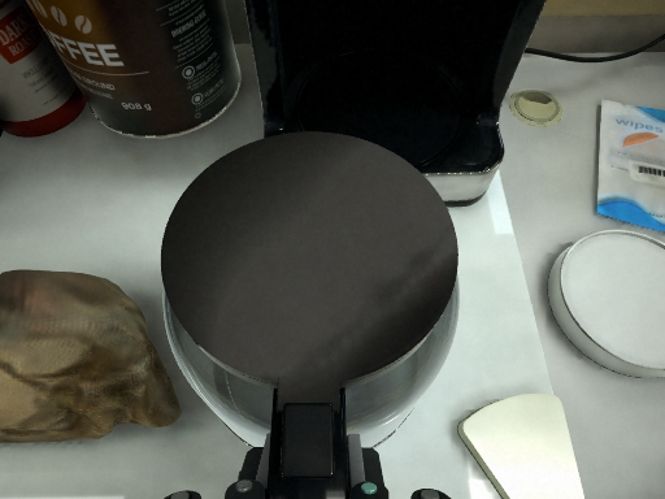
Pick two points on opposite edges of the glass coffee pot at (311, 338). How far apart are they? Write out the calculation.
Real span: about 12.5 cm
Opposite edges: (163, 315), (458, 315)
Span in pixels = 458 - 163 = 295 px
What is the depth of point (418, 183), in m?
0.20
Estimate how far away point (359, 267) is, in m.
0.18
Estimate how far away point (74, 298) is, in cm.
31.4
